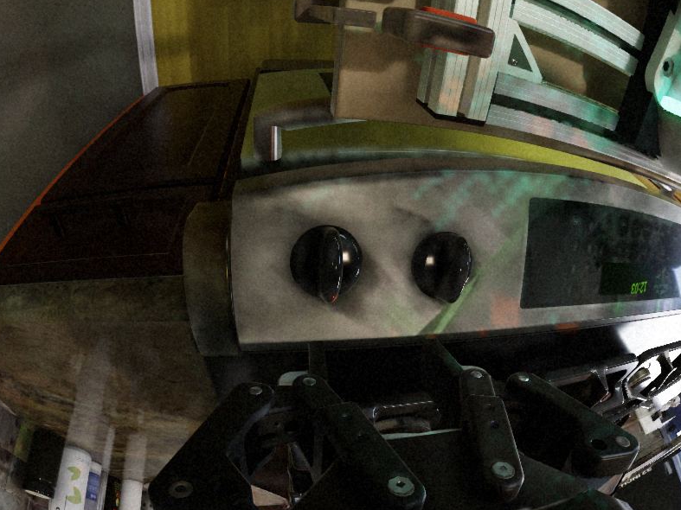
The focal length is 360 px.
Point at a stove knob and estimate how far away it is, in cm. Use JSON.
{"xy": [335, 260], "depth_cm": 19.6}
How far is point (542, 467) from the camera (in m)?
0.074
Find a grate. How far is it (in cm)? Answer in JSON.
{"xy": [556, 379], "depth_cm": 29.2}
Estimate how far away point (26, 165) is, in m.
0.376
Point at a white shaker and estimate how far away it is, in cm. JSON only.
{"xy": [129, 494], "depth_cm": 49.2}
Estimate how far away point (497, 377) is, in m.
0.320
